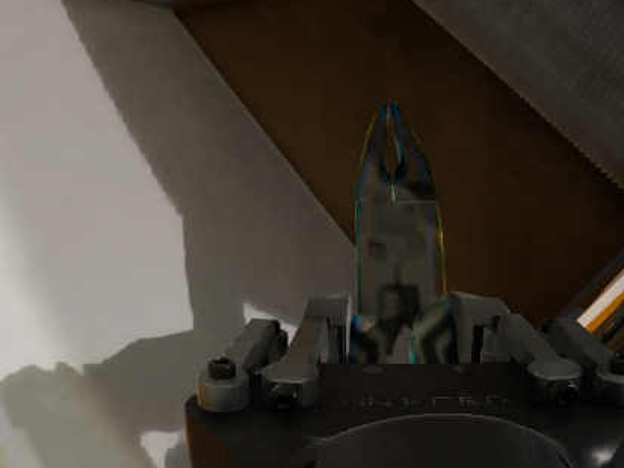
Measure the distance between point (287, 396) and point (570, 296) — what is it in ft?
1.079

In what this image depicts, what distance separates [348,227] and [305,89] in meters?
0.121

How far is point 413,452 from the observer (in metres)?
0.082

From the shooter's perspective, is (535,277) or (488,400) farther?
(535,277)

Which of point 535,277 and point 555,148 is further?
point 555,148

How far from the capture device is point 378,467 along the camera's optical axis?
0.266 ft

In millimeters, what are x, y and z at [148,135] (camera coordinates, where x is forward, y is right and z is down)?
(344, -90, -52)

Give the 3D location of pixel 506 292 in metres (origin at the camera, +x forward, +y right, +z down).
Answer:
(0.390, 0.120, 0.038)

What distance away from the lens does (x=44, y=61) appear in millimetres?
333

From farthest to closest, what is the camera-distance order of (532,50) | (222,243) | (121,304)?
(532,50)
(222,243)
(121,304)

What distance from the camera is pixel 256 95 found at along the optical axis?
438 millimetres

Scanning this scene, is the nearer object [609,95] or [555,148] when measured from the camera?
[609,95]

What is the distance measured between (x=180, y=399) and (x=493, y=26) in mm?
341

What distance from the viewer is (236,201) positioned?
1.142ft

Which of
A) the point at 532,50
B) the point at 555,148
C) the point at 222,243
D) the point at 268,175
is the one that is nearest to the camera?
the point at 222,243

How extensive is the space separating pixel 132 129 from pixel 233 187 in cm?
6.4

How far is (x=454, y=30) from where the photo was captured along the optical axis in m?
0.490

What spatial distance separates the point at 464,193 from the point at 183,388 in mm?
256

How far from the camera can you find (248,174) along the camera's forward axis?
372 millimetres

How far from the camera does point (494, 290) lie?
0.388m

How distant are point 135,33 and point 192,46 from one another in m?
0.048

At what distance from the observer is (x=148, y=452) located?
22.1 cm

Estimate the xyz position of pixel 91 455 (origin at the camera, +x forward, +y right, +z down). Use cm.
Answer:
(20.7, -7.6, 7.8)
